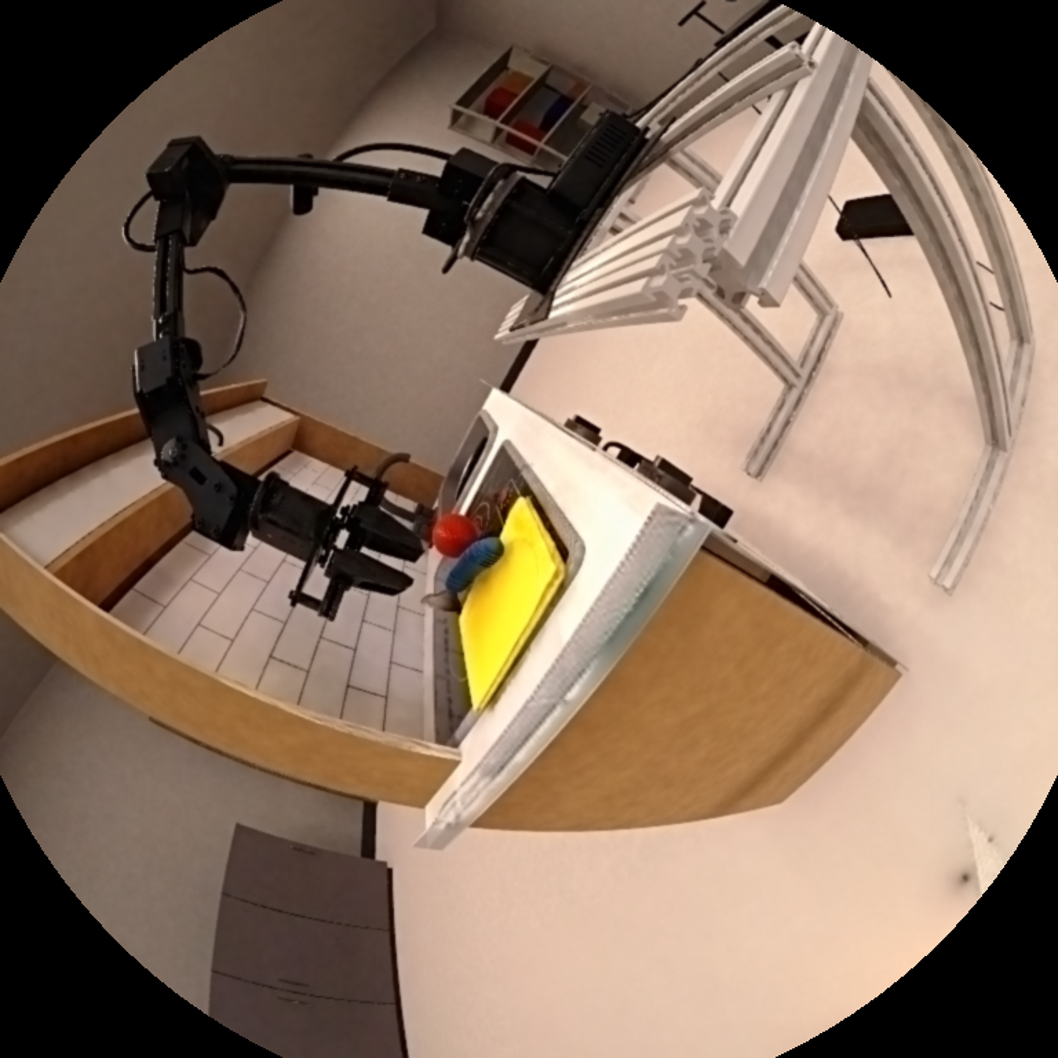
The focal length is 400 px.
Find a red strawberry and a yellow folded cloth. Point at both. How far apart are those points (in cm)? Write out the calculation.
Red strawberry: pixel (455, 539), depth: about 34.4 cm
Yellow folded cloth: pixel (529, 562), depth: about 22.8 cm
Gap across the image: about 6.5 cm
Depth gap = 34.4 - 22.8 = 11.6 cm
Total distance = sqrt(gap across the image^2 + depth gap^2) = sqrt(6.5^2 + 11.6^2) = 13.3 cm
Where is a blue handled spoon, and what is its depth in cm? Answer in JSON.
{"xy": [474, 565], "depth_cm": 27.8}
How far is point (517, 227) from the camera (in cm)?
25.9
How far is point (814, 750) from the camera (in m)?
0.346
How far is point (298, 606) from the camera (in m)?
0.358
